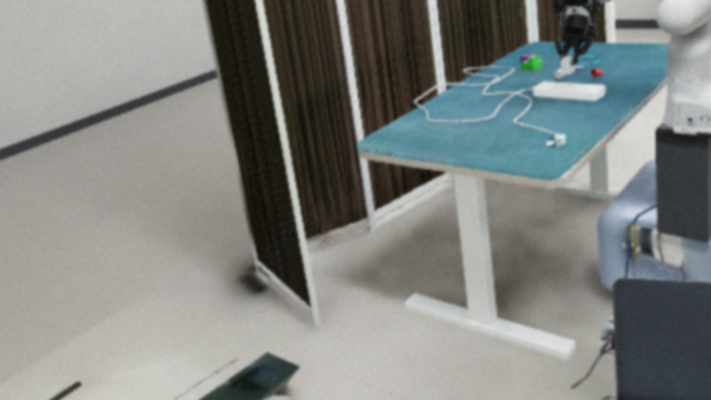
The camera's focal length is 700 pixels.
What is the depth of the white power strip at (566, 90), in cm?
232.1
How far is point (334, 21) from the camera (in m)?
2.861
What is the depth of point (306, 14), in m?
2.805
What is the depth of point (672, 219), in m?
2.070
